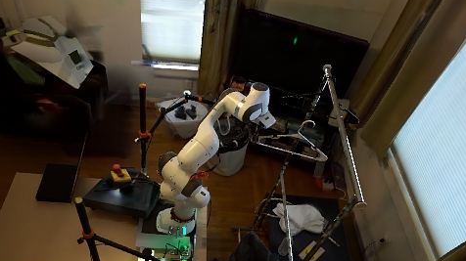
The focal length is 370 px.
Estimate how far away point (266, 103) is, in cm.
157.5
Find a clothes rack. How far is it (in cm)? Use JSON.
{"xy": [350, 165], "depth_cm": 137.3}
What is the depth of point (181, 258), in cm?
199.4
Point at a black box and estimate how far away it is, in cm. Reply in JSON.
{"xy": [149, 195], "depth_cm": 211.1}
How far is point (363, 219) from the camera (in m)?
3.054
